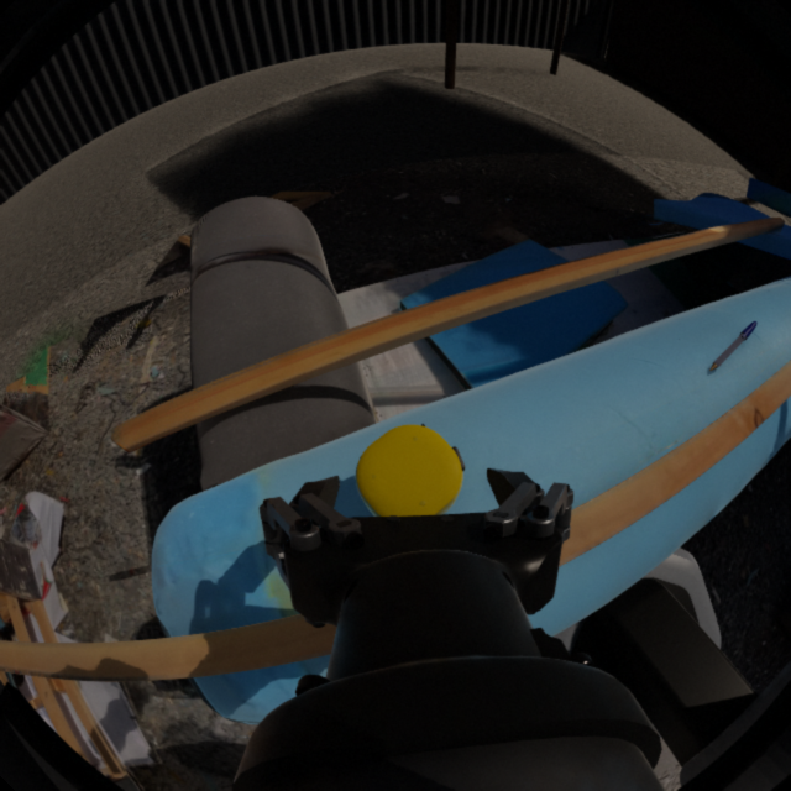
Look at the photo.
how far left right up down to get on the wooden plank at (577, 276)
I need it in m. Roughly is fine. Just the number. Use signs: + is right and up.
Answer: (0.26, 0.20)
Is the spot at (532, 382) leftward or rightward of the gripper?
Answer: right
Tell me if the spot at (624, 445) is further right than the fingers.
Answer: Yes.
